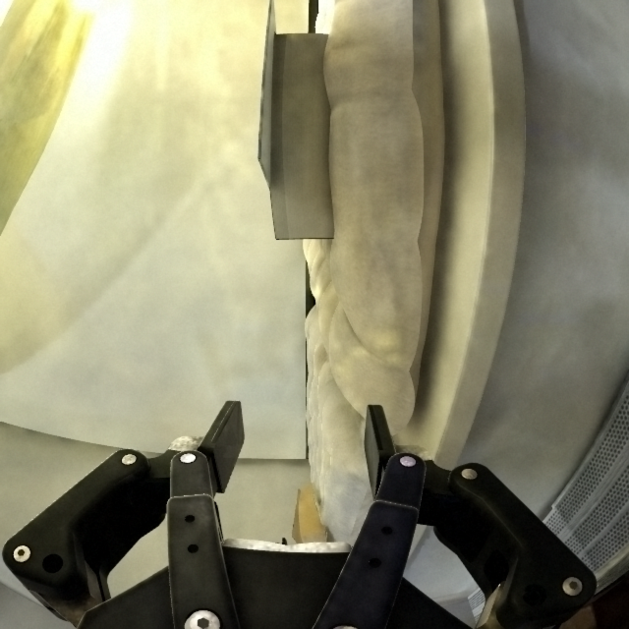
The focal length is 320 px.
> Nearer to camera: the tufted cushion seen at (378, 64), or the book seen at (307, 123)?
The tufted cushion
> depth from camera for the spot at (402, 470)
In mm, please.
82 mm
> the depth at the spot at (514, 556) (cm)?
4.9 cm
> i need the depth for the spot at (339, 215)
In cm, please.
18.0 cm
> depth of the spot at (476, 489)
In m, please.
0.071 m
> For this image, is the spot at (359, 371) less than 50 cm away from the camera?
Yes
